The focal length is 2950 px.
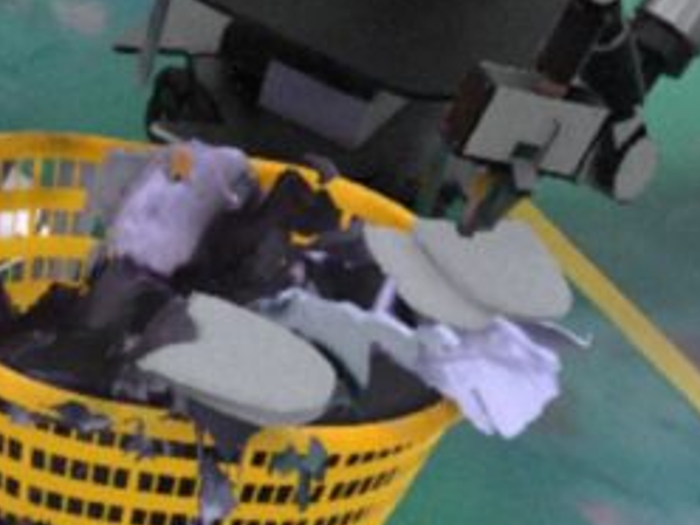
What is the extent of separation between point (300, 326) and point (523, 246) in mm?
296

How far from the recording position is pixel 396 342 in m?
2.76

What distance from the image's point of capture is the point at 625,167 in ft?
9.92

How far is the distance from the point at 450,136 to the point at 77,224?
0.49m

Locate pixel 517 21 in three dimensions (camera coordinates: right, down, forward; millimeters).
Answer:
(199, -286, 3505)

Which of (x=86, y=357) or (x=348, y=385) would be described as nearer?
(x=348, y=385)

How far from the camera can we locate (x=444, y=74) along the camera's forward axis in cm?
335.2

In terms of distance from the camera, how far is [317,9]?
133.82 inches

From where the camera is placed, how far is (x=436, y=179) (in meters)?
3.40

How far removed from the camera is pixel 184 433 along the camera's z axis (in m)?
2.73

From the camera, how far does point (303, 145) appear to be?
11.525ft

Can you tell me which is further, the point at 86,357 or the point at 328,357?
the point at 86,357

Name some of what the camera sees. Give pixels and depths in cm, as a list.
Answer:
- yellow basket (430, 419): 282.8 cm

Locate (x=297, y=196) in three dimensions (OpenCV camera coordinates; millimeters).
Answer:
(-55, -69, 3093)

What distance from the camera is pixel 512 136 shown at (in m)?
2.81

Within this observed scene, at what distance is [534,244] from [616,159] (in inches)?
4.69

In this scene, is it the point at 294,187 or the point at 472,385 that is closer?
the point at 472,385

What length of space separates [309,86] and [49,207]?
0.53m
